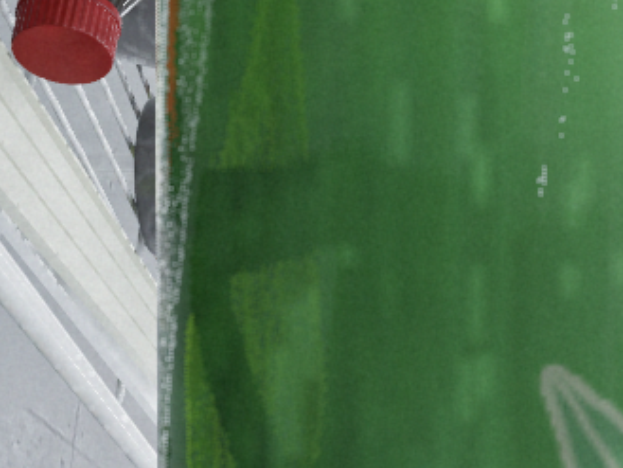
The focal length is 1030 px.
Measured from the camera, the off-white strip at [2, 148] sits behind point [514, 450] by 26.6 centimetres.
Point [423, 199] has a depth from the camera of 6.4 centimetres.
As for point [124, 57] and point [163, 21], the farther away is point [124, 57].
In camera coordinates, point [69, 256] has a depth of 39.6 centimetres.
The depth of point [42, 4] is 31.8 centimetres.
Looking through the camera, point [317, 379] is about 6.8 centimetres away.
